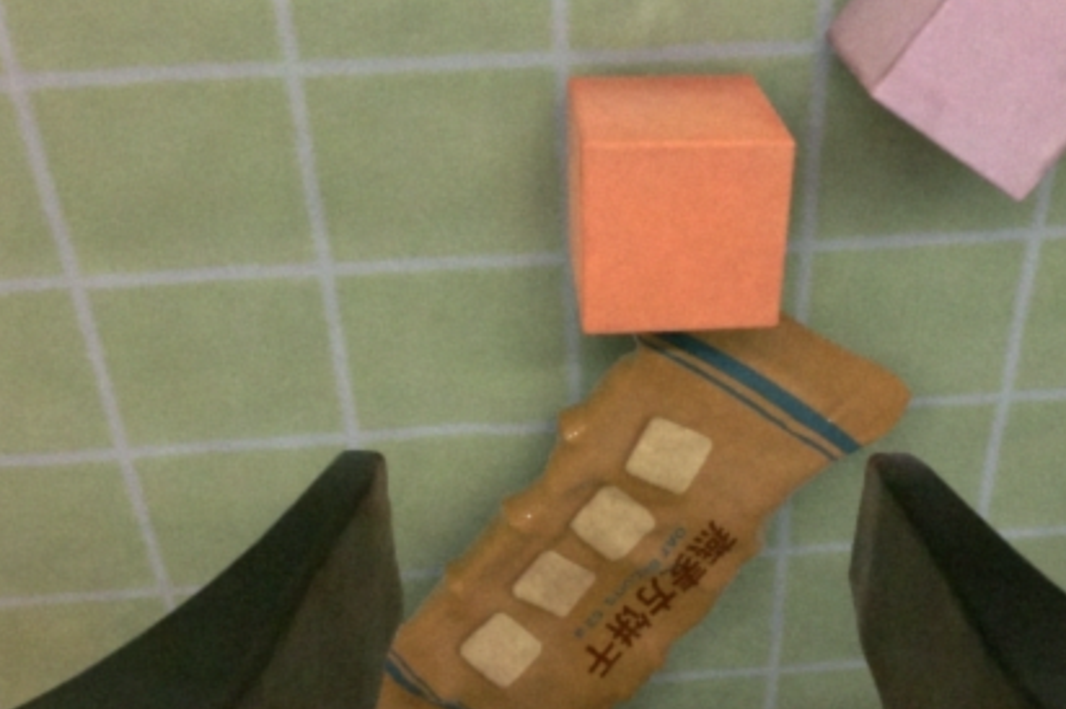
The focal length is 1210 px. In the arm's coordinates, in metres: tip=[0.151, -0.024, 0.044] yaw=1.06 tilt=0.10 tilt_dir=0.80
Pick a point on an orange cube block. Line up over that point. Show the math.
Orange cube block: at (671, 236)
Going straight down, the gripper lands at: (591, 289)
Error right in the image ≈ 0.013 m
Error up in the image ≈ 0.010 m
Image right, in the arm's axes = (cos(yaw), sin(yaw)) = (cos(1.06), sin(1.06)) = (0.489, 0.872)
Image up, in the arm's axes = (-sin(yaw), cos(yaw)) = (-0.872, 0.489)
Move = error right × image right + error up × image up = 0.013 × (0.489, 0.872) + 0.010 × (-0.872, 0.489) = (-0.002, 0.016) m
Goal = tip + move = (0.151, -0.024) + (-0.002, 0.016) = (0.149, -0.008) m
Distance to move = √((-0.002)² + 0.016²) = 0.016 m
Lined up to begin with (within 0.02 m)? 0.016 < 0.02, so yes
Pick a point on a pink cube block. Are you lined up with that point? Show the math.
Pink cube block: at (963, 34)
Going straight down, the gripper lands at: (591, 289)
Error right in the image ≈ 0.059 m
Error up in the image ≈ 0.041 m
Image right, in the arm's axes = (cos(yaw), sin(yaw)) = (cos(1.06), sin(1.06)) = (0.489, 0.872)
Image up, in the arm's axes = (-sin(yaw), cos(yaw)) = (-0.872, 0.489)
Move = error right × image right + error up × image up = 0.059 × (0.489, 0.872) + 0.041 × (-0.872, 0.489) = (-0.007, 0.071) m
Goal = tip + move = (0.151, -0.024) + (-0.007, 0.071) = (0.144, 0.047) m
Distance to move = √((-0.007)² + 0.071²) = 0.071 m
Lined up (within 0.02 m)? 0.071 ≥ 0.02, so no
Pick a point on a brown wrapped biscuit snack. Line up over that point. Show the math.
Brown wrapped biscuit snack: at (529, 604)
Going straight down, the gripper lands at: (591, 289)
Error right in the image ≈ -0.014 m
Error up in the image ≈ -0.088 m
Image right, in the arm's axes = (cos(yaw), sin(yaw)) = (cos(1.06), sin(1.06)) = (0.489, 0.872)
Image up, in the arm's axes = (-sin(yaw), cos(yaw)) = (-0.872, 0.489)
Move = error right × image right + error up × image up = -0.014 × (0.489, 0.872) + (-0.088) × (-0.872, 0.489) = (0.070, -0.055) m
Goal = tip + move = (0.151, -0.024) + (0.070, -0.055) = (0.221, -0.079) m
Distance to move = √(0.070² + (-0.055)²) = 0.089 m
Lined up to begin with (within 0.02 m)? 0.089 ≥ 0.02, so no
